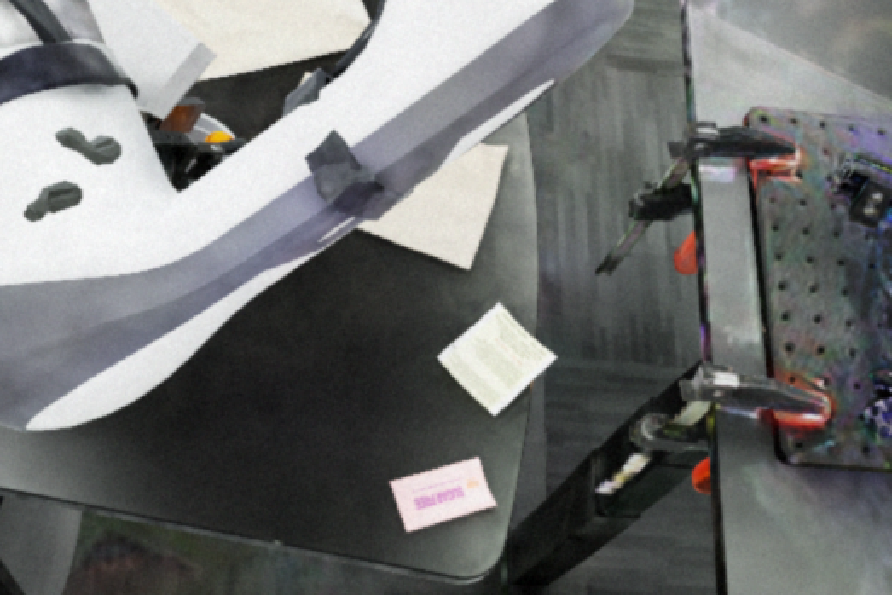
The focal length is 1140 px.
- the pink packet located at 440,503 span across: 3.4 centimeters
- the pink packet located at 440,503 estimated length: 6.2 centimeters
- distance between the yellow packet located at 514,358 and the pink packet located at 440,503: 11.8 centimeters
- depth at the yellow packet located at 514,358: 78.4 centimeters
